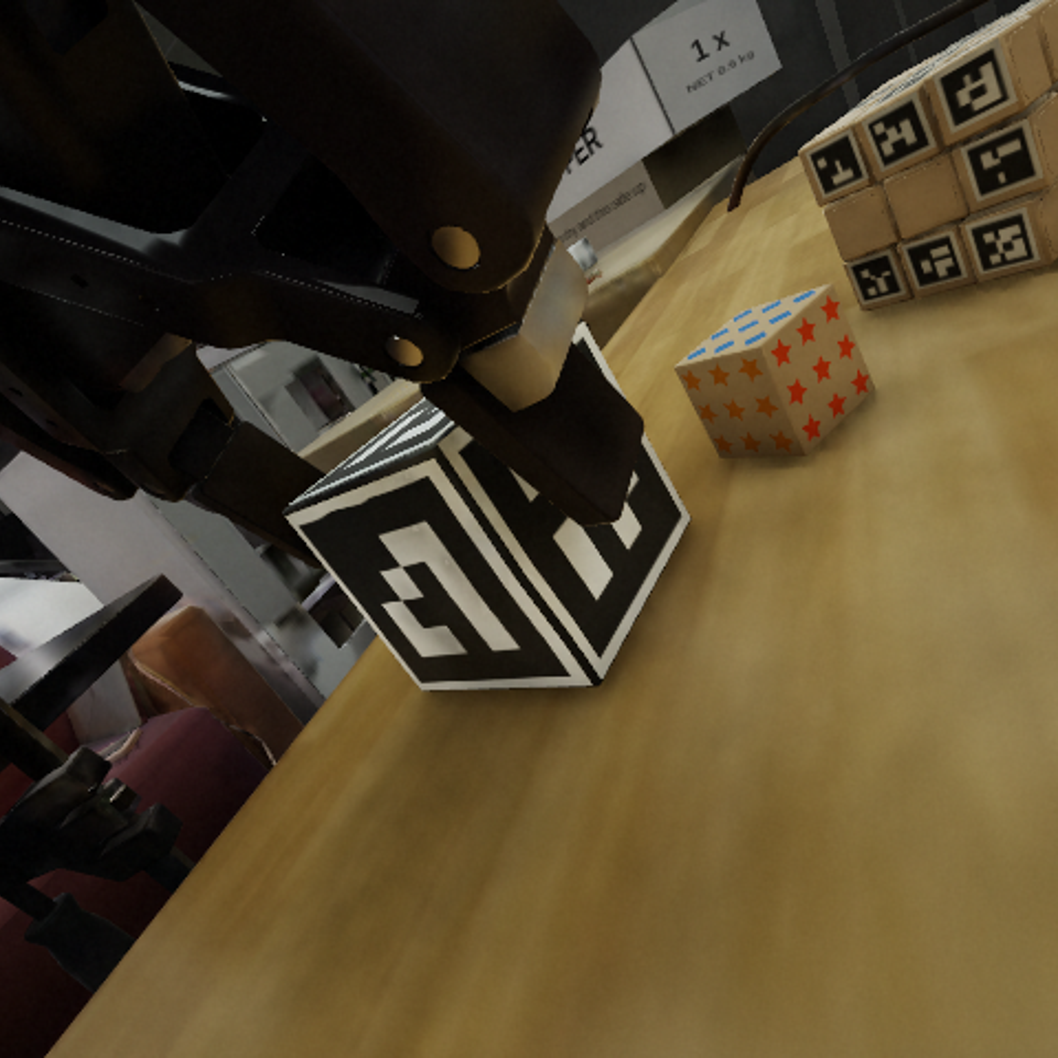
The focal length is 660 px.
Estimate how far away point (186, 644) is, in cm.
137.8
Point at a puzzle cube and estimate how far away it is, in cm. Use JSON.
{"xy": [1034, 126], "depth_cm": 15.9}
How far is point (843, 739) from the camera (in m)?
0.089
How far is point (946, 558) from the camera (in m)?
0.106
